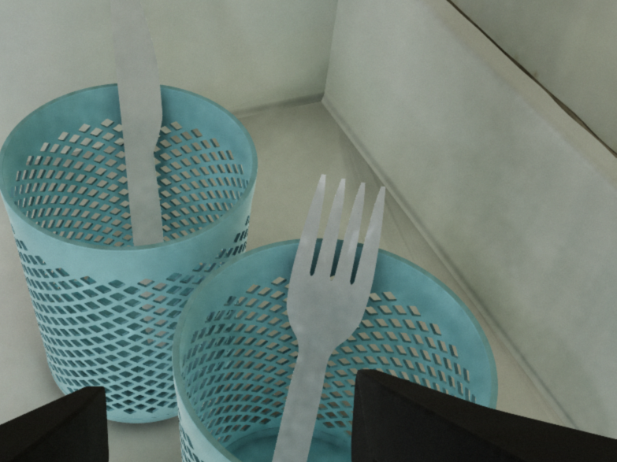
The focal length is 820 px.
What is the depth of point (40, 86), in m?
0.431
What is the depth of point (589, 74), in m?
0.309
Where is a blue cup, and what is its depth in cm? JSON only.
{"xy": [87, 352], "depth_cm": 30.8}
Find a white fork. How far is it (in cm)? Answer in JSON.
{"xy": [342, 305], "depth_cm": 26.3}
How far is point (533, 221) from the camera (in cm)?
34.1
